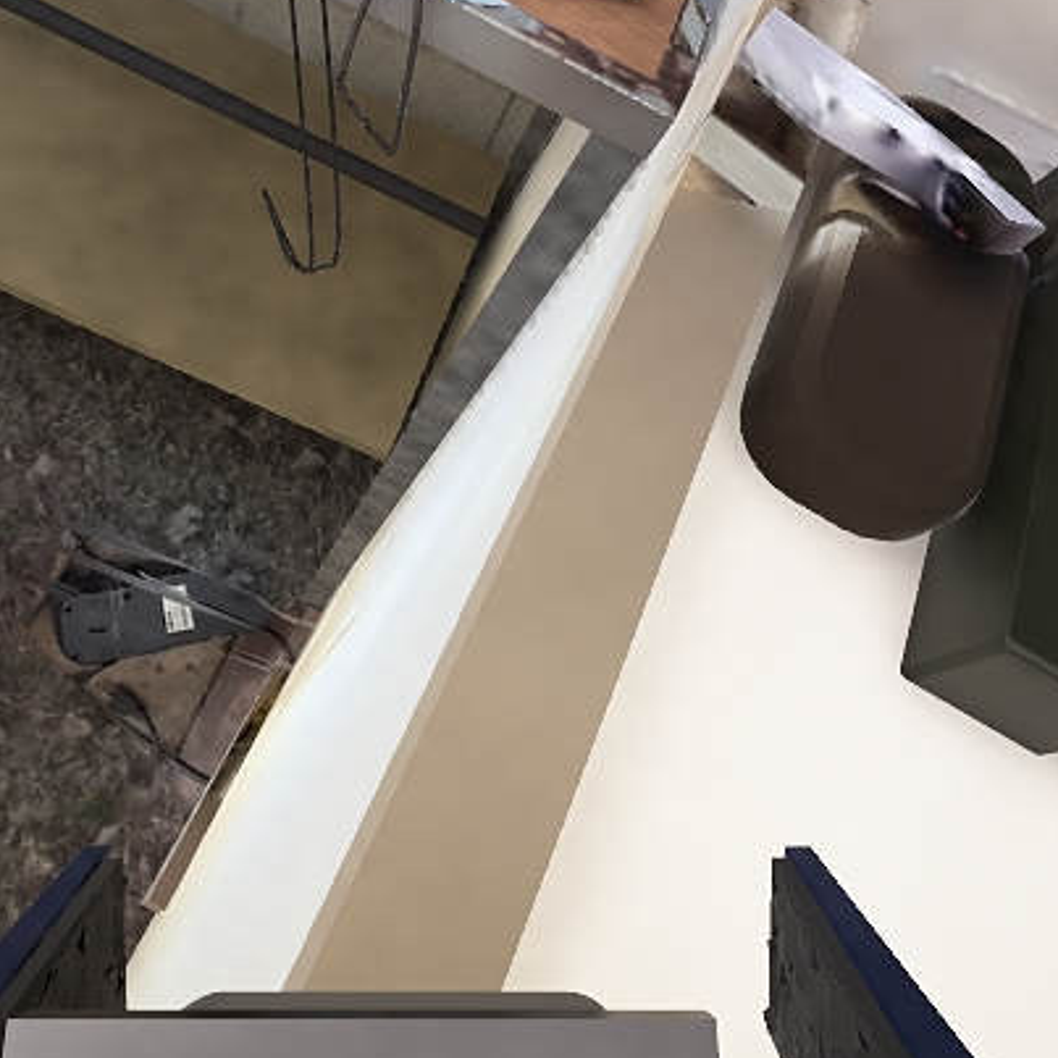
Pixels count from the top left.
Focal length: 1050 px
Operator: Does the width of the dark brown rounded slab exceed 20 cm?
Robot: no
Operator: I want to know how far the dark brown rounded slab is from the camera. Measure in cm. Just the number.
Robot: 37.6
